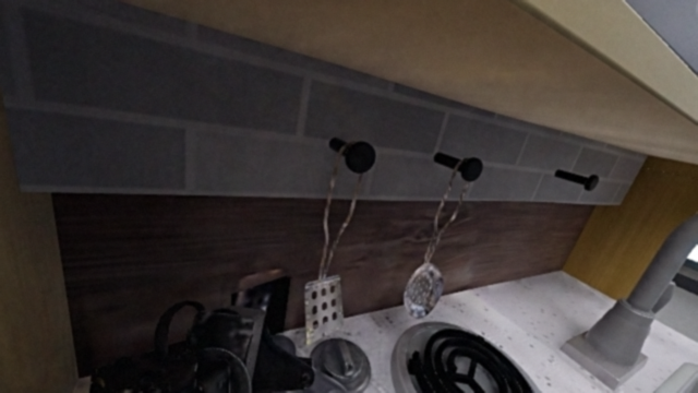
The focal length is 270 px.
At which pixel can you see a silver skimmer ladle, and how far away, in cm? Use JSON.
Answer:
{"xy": [432, 300], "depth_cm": 24.2}

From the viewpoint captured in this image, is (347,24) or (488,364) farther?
(488,364)

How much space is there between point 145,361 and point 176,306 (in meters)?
0.03

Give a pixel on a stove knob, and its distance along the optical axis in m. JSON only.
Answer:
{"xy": [332, 358], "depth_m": 0.228}

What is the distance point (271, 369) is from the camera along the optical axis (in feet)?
0.55

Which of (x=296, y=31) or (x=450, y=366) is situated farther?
(x=450, y=366)

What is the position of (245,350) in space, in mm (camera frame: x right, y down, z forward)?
(-50, 74, 131)

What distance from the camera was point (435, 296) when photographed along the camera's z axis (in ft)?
0.80

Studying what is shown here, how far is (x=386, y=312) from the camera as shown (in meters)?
0.31

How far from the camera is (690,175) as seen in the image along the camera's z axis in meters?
0.38

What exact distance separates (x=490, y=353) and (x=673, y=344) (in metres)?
0.33

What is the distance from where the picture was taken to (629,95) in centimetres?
8.1

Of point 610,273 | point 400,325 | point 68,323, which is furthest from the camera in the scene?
point 610,273

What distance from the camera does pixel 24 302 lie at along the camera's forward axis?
0.415ft

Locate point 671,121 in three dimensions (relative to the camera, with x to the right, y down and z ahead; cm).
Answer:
(12.3, -2.8, 10.4)

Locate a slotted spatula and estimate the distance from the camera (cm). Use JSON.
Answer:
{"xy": [328, 311], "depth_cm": 18.9}

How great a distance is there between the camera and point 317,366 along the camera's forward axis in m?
0.23

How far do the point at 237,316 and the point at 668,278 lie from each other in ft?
1.28

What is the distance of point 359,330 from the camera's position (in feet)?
0.91

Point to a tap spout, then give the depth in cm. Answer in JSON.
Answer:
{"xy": [687, 237], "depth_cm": 25.6}

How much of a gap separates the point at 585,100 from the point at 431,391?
218mm
